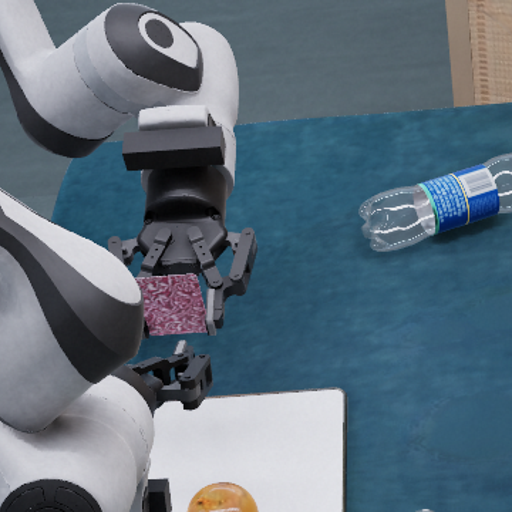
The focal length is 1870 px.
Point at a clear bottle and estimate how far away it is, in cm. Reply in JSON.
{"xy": [403, 209], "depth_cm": 200.5}
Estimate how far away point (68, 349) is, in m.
1.196
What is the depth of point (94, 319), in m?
1.192
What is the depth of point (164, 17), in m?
1.758
